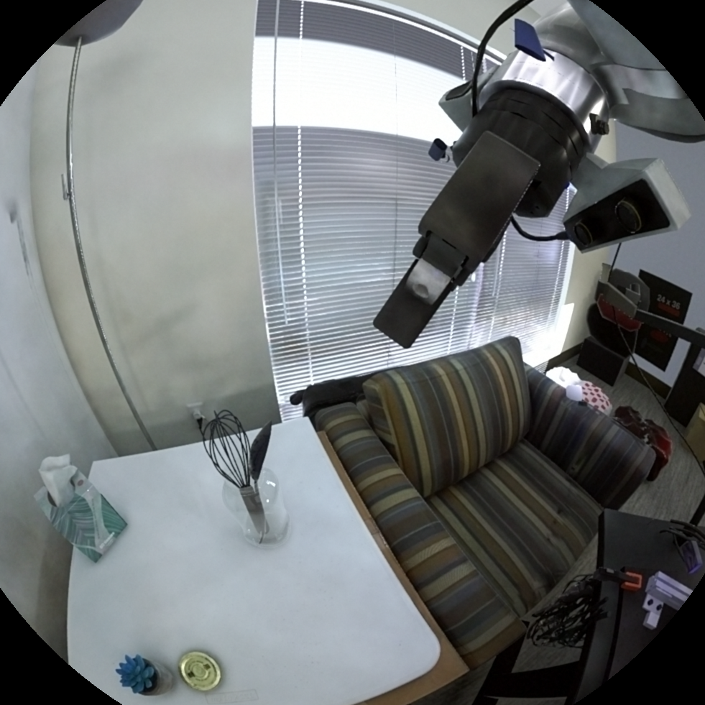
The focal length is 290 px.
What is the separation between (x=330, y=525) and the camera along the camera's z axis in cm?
44.5

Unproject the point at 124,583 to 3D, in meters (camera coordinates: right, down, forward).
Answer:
(-0.385, 0.399, 0.273)

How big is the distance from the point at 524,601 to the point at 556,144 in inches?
32.69

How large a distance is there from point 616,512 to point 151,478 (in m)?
0.942

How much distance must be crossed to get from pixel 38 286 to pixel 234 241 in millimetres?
702

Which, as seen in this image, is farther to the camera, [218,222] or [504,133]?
[218,222]

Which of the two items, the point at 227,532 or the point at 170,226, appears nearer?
the point at 227,532

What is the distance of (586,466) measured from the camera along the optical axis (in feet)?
2.230

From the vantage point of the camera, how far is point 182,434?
100.1cm

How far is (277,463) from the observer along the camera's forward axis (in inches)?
22.41

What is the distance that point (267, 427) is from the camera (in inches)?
13.02

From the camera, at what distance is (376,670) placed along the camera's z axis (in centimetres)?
22.0

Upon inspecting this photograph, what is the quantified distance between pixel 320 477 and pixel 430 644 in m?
0.376

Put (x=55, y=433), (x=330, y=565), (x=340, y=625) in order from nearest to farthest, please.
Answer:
(x=340, y=625), (x=330, y=565), (x=55, y=433)

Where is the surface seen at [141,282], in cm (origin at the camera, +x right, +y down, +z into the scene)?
(-65.5, -21.6, 71.9)

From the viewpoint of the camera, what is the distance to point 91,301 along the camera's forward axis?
45.0cm

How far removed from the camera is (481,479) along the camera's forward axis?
0.776 metres
